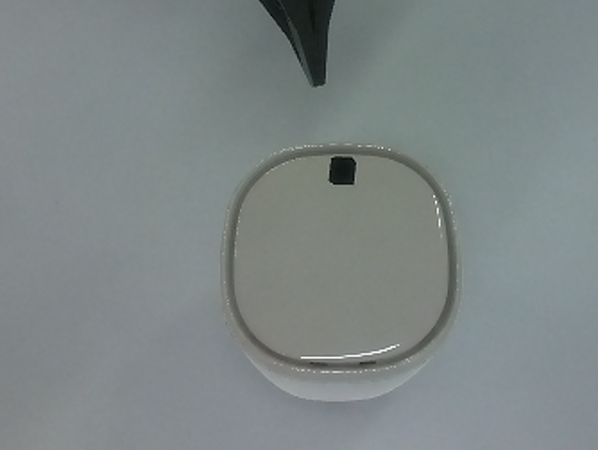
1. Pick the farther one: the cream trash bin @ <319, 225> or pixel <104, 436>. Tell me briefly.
Pixel <104, 436>, by depth.
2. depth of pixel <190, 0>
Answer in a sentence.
It's about 58.5 cm away.
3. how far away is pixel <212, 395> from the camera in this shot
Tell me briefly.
About 46.1 cm from the camera.
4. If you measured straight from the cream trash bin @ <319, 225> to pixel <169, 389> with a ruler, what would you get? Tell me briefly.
18.9 cm
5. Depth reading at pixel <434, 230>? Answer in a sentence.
I'd say 34.6 cm.
